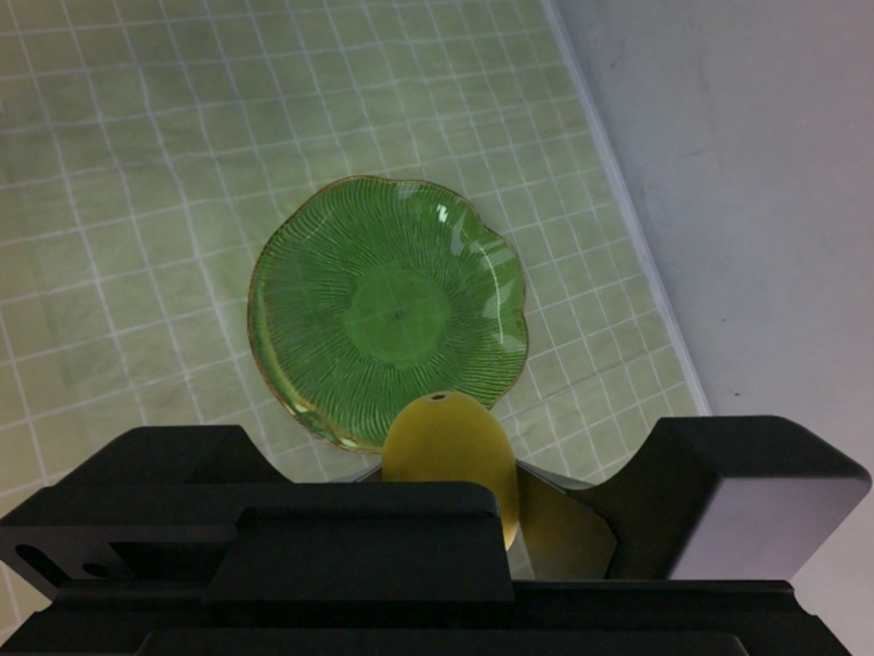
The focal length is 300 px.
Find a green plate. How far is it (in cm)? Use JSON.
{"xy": [446, 285], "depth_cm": 28.9}
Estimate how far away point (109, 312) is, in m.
0.240
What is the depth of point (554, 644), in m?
0.023
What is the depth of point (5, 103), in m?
0.239
